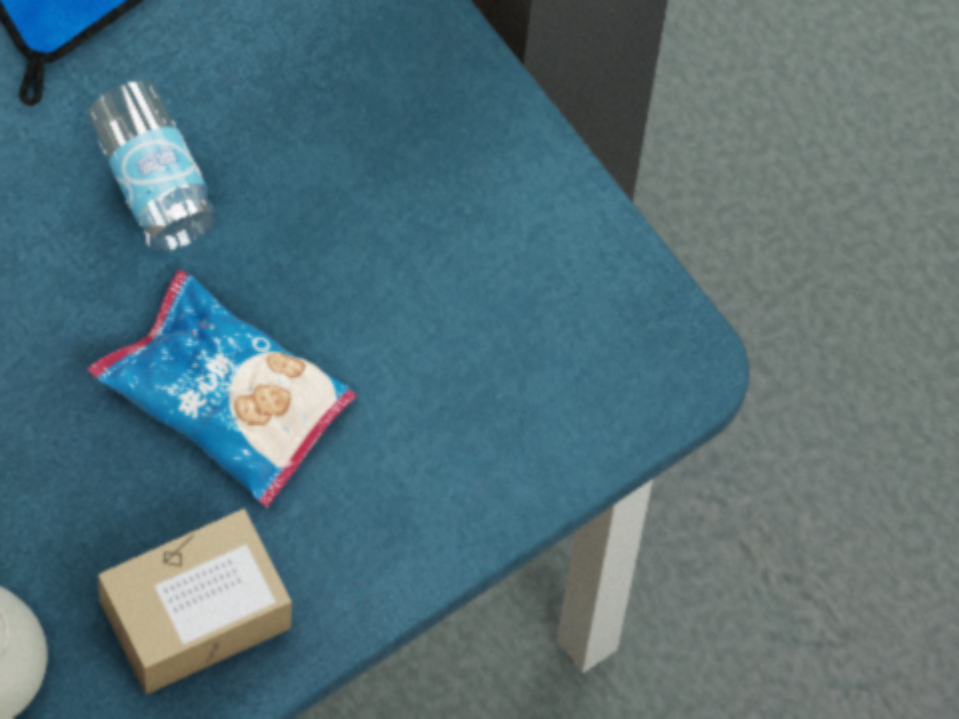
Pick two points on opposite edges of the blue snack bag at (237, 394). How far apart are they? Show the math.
Real size ~ 15.6 cm
Endpoints: (152, 329), (309, 448)
Apparent size = sqrt((309 - 152)**2 + (448 - 329)**2) = 197 px
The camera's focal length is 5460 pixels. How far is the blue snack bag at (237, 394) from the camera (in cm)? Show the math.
Depth = focal length * real size / apparent size = 5460 * 15.6 / 197 = 432.4 cm
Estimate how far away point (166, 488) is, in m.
4.188
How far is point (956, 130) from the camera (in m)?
5.108
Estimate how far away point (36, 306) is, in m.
4.255
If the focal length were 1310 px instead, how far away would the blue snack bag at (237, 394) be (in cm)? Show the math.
Depth = focal length * real size / apparent size = 1310 * 15.6 / 197 = 103.7 cm
